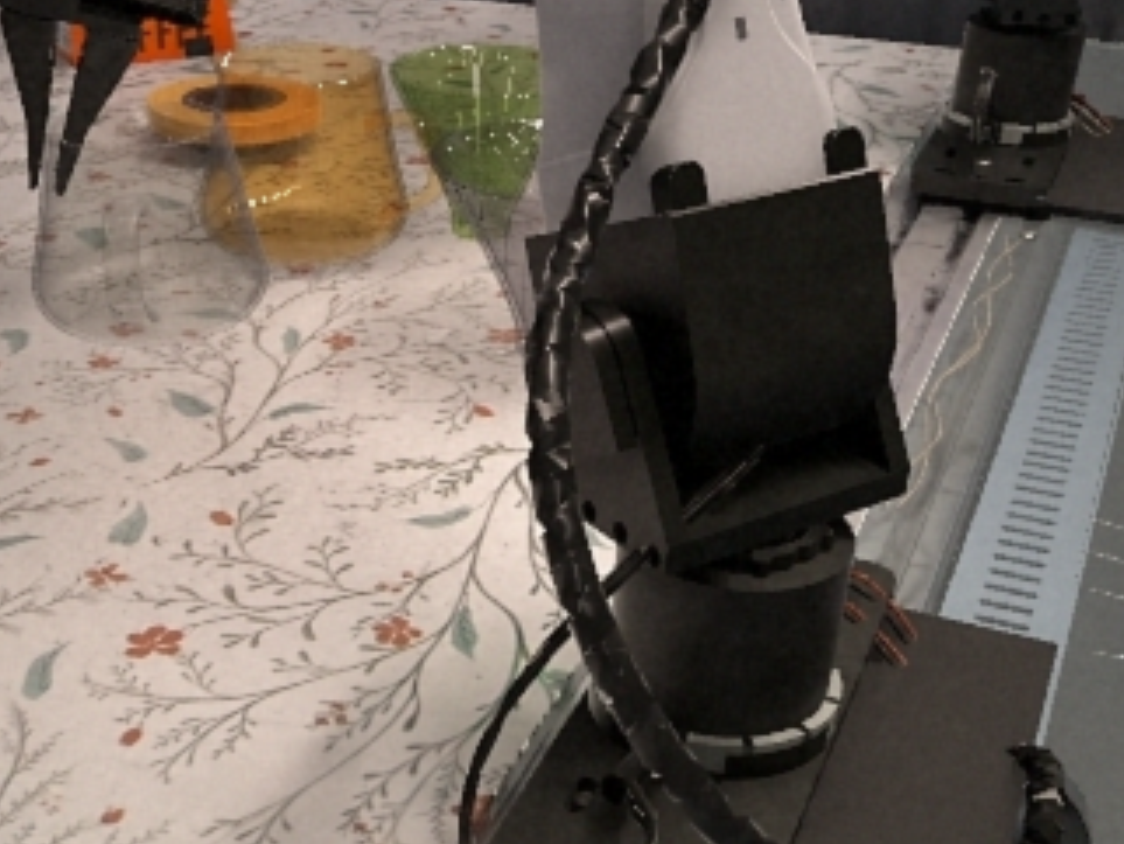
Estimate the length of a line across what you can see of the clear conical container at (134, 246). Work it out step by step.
Real size ≈ 9.1 cm
Opposite edges: (38, 224), (254, 224)
Apparent size = 254 − 38 = 216 px
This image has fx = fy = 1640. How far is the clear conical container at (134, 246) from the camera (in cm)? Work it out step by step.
Distance from the camera = focal length × real size ÷ apparent size = 1640 × 9.1 ÷ 216 = 69.1 cm
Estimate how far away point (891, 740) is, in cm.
47.2
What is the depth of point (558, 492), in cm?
33.3
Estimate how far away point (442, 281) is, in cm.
78.2
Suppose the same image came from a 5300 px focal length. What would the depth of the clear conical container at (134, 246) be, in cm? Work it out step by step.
Distance from the camera = focal length × real size ÷ apparent size = 5300 × 9.1 ÷ 216 = 223.3 cm
